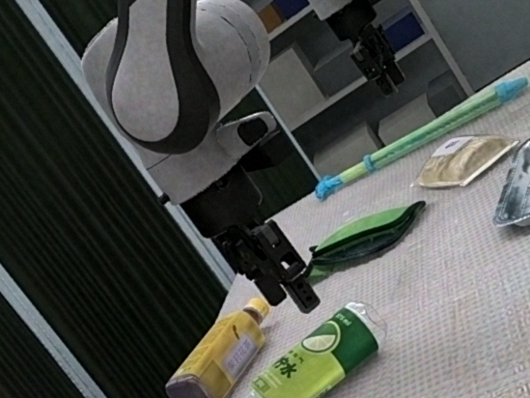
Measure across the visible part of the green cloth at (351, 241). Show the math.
Real size ≈ 17.3 cm
Edge pixels: (310, 260), (418, 212)
Size in pixels = √((418 - 310)² + (260 - 212)²) = 118 px
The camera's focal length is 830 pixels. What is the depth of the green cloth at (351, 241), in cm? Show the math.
Depth = focal length × real size / size in pixels = 830 × 17.3 / 118 = 121.7 cm
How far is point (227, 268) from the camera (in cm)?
203.5
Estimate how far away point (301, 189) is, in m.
2.31
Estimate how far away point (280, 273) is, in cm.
81.3
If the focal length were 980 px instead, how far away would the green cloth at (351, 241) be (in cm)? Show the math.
Depth = focal length × real size / size in pixels = 980 × 17.3 / 118 = 143.7 cm
